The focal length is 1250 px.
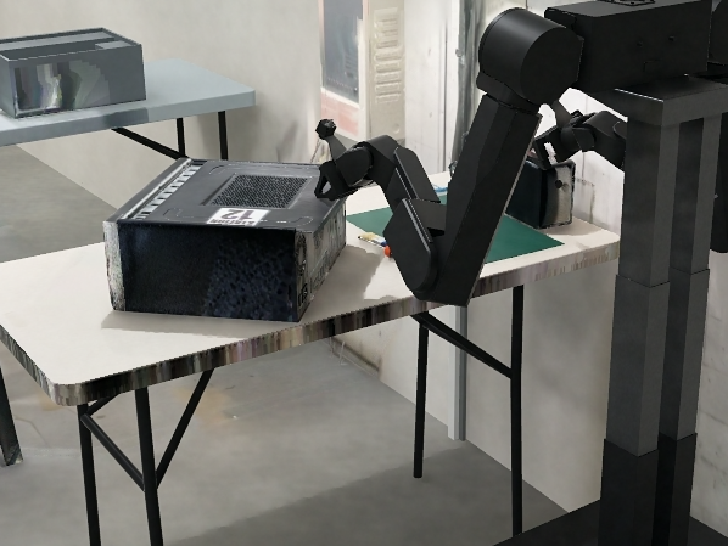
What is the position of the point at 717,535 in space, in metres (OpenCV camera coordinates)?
(0.703, 0.523, 2.480)

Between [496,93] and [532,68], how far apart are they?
0.244 ft

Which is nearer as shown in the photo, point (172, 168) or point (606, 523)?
point (606, 523)

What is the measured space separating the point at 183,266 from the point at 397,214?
16.59 inches

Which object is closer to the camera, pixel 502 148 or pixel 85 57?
pixel 502 148

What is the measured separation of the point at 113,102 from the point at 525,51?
7.064ft

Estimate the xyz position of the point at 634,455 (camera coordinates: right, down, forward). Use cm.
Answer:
(45.3, 30.6, 209.0)

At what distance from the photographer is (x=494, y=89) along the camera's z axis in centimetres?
188.8

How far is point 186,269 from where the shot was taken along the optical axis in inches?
87.12

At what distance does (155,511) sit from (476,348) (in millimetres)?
781

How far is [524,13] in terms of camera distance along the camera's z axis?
1874 millimetres

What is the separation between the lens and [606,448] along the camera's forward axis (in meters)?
2.143

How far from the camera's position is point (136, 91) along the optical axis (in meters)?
3.755

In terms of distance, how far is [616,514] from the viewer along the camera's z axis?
2.161m

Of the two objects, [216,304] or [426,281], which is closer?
[426,281]

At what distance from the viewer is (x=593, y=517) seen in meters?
2.550

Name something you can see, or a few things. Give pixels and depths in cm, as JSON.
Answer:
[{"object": "black computer tower case", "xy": [183, 277], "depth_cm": 222.0}, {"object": "grey rectangular box", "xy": [67, 68], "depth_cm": 362.3}, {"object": "black vented panel", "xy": [203, 183], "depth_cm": 242.4}]

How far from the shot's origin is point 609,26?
1.878m
